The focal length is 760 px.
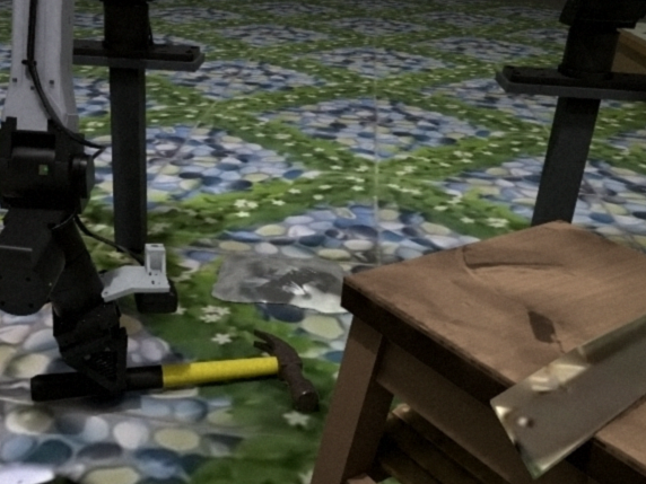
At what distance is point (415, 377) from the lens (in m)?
0.530

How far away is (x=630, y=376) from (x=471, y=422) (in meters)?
0.098

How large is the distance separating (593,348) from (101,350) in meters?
0.477

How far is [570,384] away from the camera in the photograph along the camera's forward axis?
1.455 ft

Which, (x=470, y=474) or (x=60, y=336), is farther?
(x=60, y=336)

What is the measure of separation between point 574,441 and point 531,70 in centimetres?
75.1

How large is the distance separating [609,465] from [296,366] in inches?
19.62

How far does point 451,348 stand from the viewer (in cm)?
47.8

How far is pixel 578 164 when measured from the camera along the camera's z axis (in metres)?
1.079

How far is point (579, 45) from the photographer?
3.324 feet

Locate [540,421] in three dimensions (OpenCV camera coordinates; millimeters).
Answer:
(112, 94, 413)

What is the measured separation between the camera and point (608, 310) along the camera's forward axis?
0.539m

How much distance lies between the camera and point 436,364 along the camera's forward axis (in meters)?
0.492

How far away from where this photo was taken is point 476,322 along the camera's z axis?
0.508 meters

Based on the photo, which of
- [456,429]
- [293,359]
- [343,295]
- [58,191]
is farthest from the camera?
[293,359]

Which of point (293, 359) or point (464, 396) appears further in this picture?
point (293, 359)

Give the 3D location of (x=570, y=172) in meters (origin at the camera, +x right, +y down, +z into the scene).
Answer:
(0.336, -0.096, 1.084)
